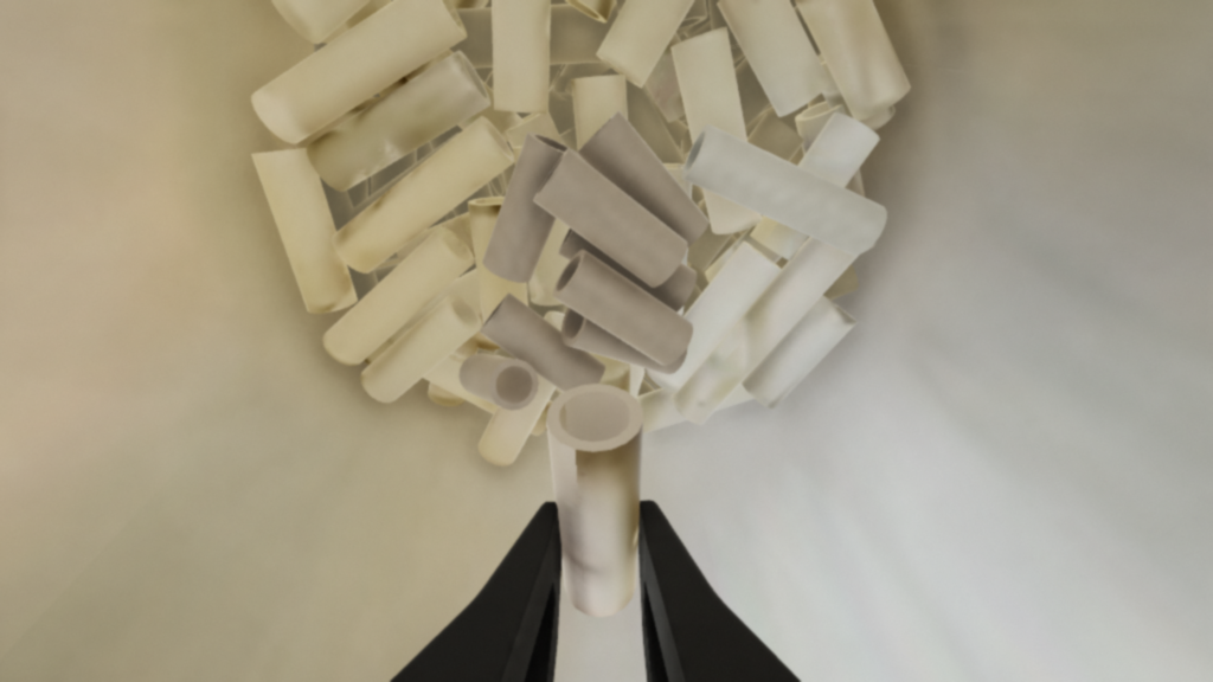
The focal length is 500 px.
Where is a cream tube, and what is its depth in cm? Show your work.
Location: (429, 188)
Edges: (344, 261), (501, 136)
Size in the image = sqrt((501 - 344)**2 + (261 - 136)**2) = 201 px
Physical size ~ 6.9 cm
Distance = focal length * physical size / size in the image = 500 * 6.9 / 201 = 17.2 cm
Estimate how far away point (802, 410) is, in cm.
20.2
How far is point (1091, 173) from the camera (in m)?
0.111
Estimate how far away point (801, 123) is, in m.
0.178
